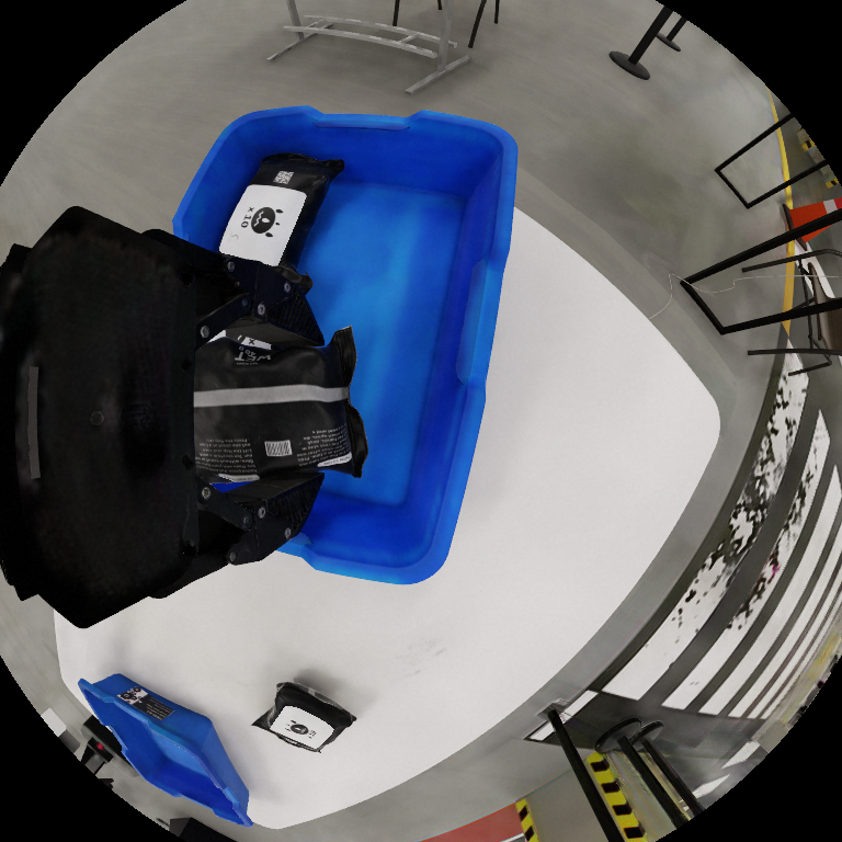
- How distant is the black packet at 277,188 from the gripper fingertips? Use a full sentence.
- Right now, the black packet at 277,188 is 7 in from the gripper tips.
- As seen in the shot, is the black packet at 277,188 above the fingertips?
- Yes.
